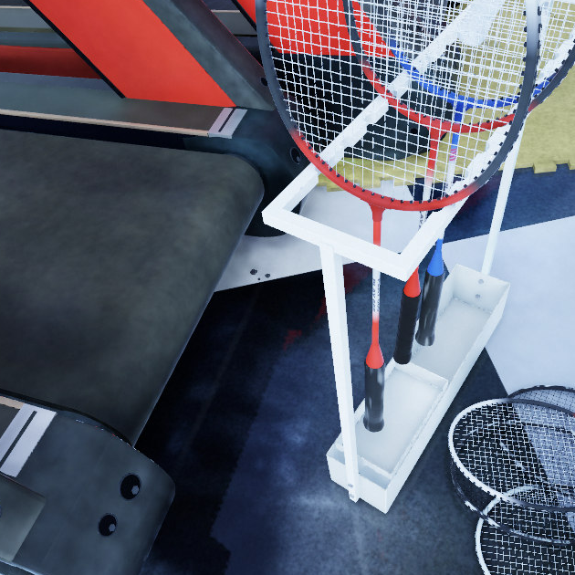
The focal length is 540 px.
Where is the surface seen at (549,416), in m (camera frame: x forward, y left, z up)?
(0.898, -0.437, -0.215)

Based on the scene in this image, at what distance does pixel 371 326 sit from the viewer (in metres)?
1.070

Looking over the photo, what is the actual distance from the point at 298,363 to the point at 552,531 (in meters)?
0.493

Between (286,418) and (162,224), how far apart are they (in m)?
0.401

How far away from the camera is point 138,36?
1035mm

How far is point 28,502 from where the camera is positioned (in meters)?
0.588

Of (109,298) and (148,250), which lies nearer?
(109,298)

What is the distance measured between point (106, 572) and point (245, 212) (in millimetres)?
618

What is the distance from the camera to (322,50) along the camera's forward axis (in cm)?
118.5

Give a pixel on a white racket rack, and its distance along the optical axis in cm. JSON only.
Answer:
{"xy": [485, 305], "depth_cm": 104.4}

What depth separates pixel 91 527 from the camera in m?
0.617

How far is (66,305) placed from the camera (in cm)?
82.8

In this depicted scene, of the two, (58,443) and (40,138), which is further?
(40,138)

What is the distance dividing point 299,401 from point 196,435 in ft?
0.642

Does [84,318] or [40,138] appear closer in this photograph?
[84,318]

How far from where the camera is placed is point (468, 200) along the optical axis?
1.265 m

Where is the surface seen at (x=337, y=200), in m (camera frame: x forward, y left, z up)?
(1.329, -0.121, 0.211)

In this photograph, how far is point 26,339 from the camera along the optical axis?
2.600 feet
